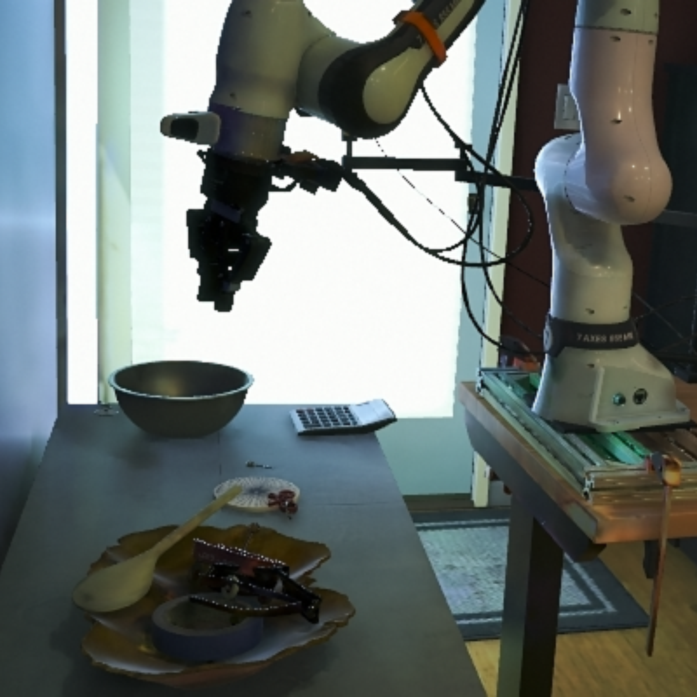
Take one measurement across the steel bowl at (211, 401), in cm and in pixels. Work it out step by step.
Physical size ≈ 17.0 cm
Edges: (117, 399), (245, 399)
Apparent size = 245 - 117 = 128 px
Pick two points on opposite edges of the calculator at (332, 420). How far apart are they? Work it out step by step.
Physical size ≈ 14.7 cm
Edges: (292, 426), (393, 412)
Apparent size = √((393 - 292)² + (426 - 412)²) = 102 px
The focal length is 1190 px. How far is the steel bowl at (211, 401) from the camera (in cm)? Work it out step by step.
Distance = focal length · physical size / apparent size = 1190 · 17.0 / 128 = 158.0 cm
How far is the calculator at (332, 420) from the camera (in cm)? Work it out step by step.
Distance = focal length · physical size / apparent size = 1190 · 14.7 / 102 = 171.5 cm
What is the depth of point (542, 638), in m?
1.736
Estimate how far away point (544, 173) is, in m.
1.656
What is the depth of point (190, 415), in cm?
160.8
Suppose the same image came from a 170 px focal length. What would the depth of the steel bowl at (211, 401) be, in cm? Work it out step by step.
Distance = focal length · physical size / apparent size = 170 · 17.0 / 128 = 22.6 cm
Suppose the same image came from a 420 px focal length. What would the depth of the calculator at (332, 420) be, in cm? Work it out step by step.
Distance = focal length · physical size / apparent size = 420 · 14.7 / 102 = 60.5 cm
